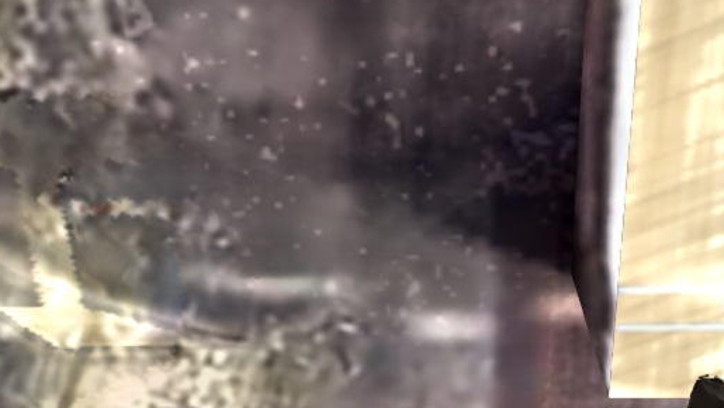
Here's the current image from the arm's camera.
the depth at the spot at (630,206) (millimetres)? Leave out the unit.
151
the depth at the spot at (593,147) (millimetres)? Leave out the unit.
176
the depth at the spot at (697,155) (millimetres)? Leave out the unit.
147
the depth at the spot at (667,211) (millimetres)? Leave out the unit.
151
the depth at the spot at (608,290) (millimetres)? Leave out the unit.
165
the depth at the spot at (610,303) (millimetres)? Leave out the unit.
163
